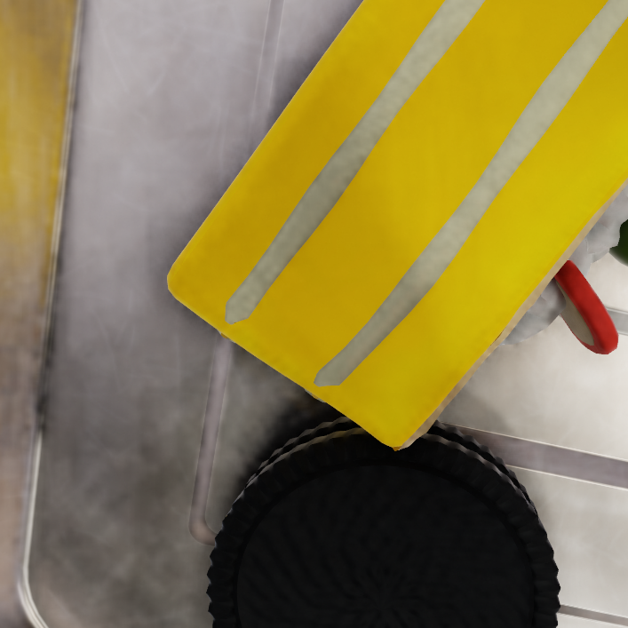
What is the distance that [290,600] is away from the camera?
0.10 meters

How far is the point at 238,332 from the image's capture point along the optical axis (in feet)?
0.26

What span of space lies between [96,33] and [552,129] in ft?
0.21

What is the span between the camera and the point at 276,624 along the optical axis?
0.10m

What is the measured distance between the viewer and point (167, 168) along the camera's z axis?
0.347ft

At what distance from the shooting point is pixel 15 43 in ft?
0.33

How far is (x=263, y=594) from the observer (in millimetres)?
97

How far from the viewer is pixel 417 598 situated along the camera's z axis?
0.09 m

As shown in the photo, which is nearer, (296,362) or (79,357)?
(296,362)

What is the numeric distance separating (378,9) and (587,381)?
0.06 metres

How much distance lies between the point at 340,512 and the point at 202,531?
2.7 cm

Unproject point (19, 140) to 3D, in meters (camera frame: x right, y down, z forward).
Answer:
(-0.037, -0.022, 0.103)

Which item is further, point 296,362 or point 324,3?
point 324,3

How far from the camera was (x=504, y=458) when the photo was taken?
4.05 inches

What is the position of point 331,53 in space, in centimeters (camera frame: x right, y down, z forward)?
(0.2, -2.5, 7.4)

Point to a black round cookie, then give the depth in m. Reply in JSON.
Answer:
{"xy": [424, 592], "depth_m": 0.094}
